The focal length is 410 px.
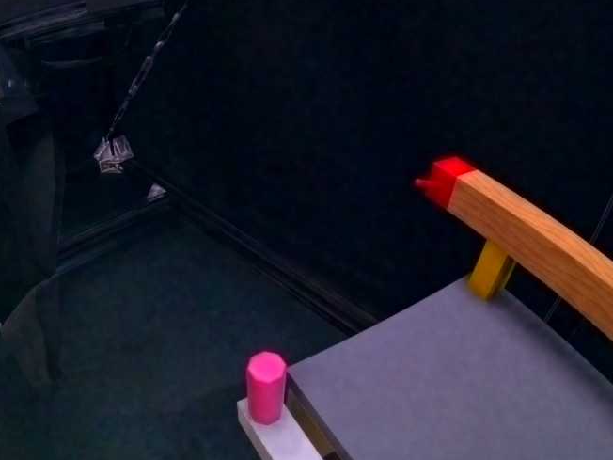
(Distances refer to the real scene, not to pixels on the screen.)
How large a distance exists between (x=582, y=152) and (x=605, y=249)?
5.6 centimetres

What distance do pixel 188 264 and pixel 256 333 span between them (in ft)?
0.382

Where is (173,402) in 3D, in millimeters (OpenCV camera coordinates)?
(-101, 134, 287)

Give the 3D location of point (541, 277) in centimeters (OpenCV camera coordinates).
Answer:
(10.4, 2.0, 16.0)

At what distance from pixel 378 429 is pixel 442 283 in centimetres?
19.2

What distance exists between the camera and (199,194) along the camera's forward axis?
49.4 centimetres

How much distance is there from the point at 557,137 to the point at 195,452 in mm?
314

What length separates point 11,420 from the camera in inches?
9.42

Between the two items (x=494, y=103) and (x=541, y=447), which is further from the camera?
(x=494, y=103)

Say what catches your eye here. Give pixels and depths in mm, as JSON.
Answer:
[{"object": "pink rod", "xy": [262, 397], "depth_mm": 125}, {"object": "rail", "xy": [607, 282], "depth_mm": 133}]

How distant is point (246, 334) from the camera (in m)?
0.354

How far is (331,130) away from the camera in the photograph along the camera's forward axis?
0.318 meters

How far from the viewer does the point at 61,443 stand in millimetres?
237

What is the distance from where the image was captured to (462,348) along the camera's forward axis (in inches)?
6.55

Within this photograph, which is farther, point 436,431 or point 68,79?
point 68,79

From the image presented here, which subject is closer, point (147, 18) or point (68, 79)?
point (147, 18)

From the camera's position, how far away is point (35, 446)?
0.228 metres

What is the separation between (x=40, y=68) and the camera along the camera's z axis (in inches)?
3.50
